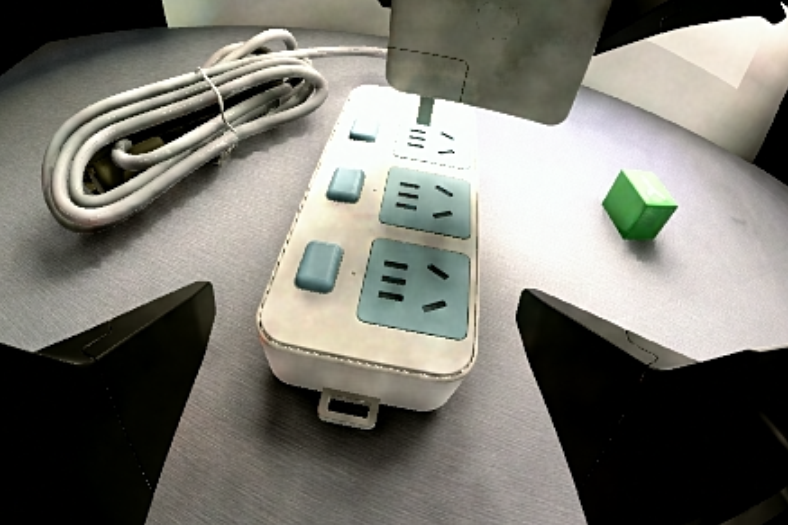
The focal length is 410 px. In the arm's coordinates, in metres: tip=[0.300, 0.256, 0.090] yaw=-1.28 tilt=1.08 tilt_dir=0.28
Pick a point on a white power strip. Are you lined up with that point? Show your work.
White power strip: pixel (399, 228)
Where the gripper would land if lowered vertically: (366, 327)
Error right in the picture ~ 0.012 m
Error up in the picture ~ 0.041 m
Picture right, in the arm's axes = (cos(yaw), sin(yaw)) = (cos(-1.28), sin(-1.28)) = (0.287, -0.958)
Picture up, in the arm's axes = (-sin(yaw), cos(yaw)) = (0.958, 0.287)
Move = error right * picture right + error up * picture up = 0.012 * (0.287, -0.958) + 0.041 * (0.958, 0.287) = (0.043, 0.000) m
New position = tip + move = (0.300, 0.256) + (0.043, 0.000) = (0.343, 0.256) m
Distance to move = sqrt(0.043**2 + 0.000**2) = 0.043 m
Lined up (within 0.02 m)? 0.043 >= 0.02, so no
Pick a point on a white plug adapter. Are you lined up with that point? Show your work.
White plug adapter: pixel (485, 22)
Where the gripper would land if lowered vertically: (366, 327)
Error right in the picture ~ 0.037 m
Error up in the picture ~ 0.076 m
Picture right, in the arm's axes = (cos(yaw), sin(yaw)) = (cos(-1.28), sin(-1.28)) = (0.287, -0.958)
Picture up, in the arm's axes = (-sin(yaw), cos(yaw)) = (0.958, 0.287)
Move = error right * picture right + error up * picture up = 0.037 * (0.287, -0.958) + 0.076 * (0.958, 0.287) = (0.083, -0.014) m
New position = tip + move = (0.300, 0.256) + (0.083, -0.014) = (0.383, 0.242) m
Distance to move = sqrt(0.083**2 + (-0.014)**2) = 0.084 m
Lined up (within 0.02 m)? 0.084 >= 0.02, so no
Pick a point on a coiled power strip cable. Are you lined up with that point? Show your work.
Coiled power strip cable: pixel (226, 107)
Where the gripper would land if lowered vertically: (366, 327)
Error right in the picture ~ -0.079 m
Error up in the picture ~ 0.153 m
Picture right, in the arm's axes = (cos(yaw), sin(yaw)) = (cos(-1.28), sin(-1.28)) = (0.287, -0.958)
Picture up, in the arm's axes = (-sin(yaw), cos(yaw)) = (0.958, 0.287)
Move = error right * picture right + error up * picture up = -0.079 * (0.287, -0.958) + 0.153 * (0.958, 0.287) = (0.124, 0.120) m
New position = tip + move = (0.300, 0.256) + (0.124, 0.120) = (0.424, 0.376) m
Distance to move = sqrt(0.124**2 + 0.120**2) = 0.173 m
Lined up (within 0.02 m)? 0.173 >= 0.02, so no
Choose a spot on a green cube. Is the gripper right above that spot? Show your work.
Green cube: pixel (637, 202)
Where the gripper would land if lowered vertically: (366, 327)
Error right in the picture ~ 0.149 m
Error up in the picture ~ 0.080 m
Picture right, in the arm's axes = (cos(yaw), sin(yaw)) = (cos(-1.28), sin(-1.28)) = (0.287, -0.958)
Picture up, in the arm's axes = (-sin(yaw), cos(yaw)) = (0.958, 0.287)
Move = error right * picture right + error up * picture up = 0.149 * (0.287, -0.958) + 0.080 * (0.958, 0.287) = (0.119, -0.120) m
New position = tip + move = (0.300, 0.256) + (0.119, -0.120) = (0.419, 0.136) m
Distance to move = sqrt(0.119**2 + (-0.120)**2) = 0.169 m
Lined up (within 0.02 m)? 0.169 >= 0.02, so no
